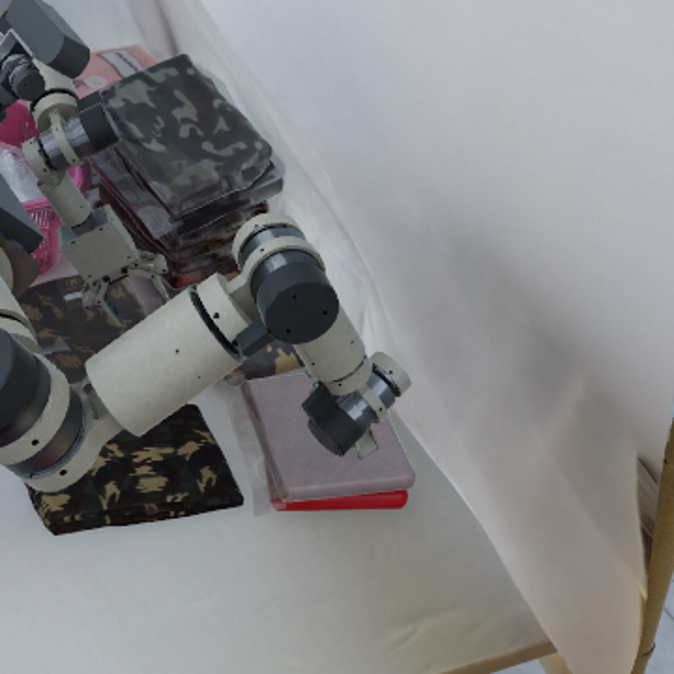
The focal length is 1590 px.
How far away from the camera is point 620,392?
5.217 feet

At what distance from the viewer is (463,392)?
1903 mm

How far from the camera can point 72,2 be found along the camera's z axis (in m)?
3.118

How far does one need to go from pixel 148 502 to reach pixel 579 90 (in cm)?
94.1

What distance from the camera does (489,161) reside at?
1.628m

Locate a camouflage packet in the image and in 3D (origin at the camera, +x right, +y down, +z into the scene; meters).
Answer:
(175, 143), at (-0.262, -0.313, 2.561)

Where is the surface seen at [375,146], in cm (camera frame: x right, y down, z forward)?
(4.5, -22.2, 186.1)

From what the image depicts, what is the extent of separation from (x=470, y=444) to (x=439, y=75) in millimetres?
502

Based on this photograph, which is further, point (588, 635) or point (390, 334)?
point (390, 334)

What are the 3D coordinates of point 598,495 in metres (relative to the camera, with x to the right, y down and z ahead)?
(0.276, 0.168, 1.708)

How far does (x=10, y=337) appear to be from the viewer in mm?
1565

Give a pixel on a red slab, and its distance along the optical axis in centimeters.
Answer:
(380,498), 219.3 centimeters

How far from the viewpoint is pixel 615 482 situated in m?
1.670

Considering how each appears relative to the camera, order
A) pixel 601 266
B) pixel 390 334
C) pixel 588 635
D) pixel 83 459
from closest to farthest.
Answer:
pixel 601 266 < pixel 83 459 < pixel 588 635 < pixel 390 334

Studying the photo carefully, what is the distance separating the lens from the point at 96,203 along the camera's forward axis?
274.6cm

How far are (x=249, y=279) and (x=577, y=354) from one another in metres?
0.339

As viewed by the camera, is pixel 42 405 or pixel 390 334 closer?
pixel 42 405

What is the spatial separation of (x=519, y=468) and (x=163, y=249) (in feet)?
3.070

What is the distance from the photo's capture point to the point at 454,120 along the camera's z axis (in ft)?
5.455
